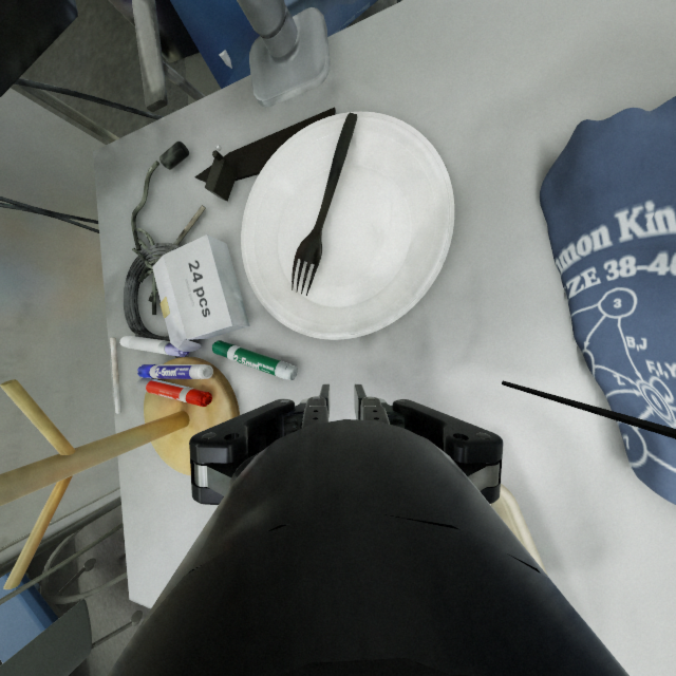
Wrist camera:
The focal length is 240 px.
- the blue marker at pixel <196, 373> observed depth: 12 in
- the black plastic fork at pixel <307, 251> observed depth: 10 in
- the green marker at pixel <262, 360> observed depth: 11 in
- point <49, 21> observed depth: 6 in
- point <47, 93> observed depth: 28 in
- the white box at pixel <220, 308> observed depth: 11 in
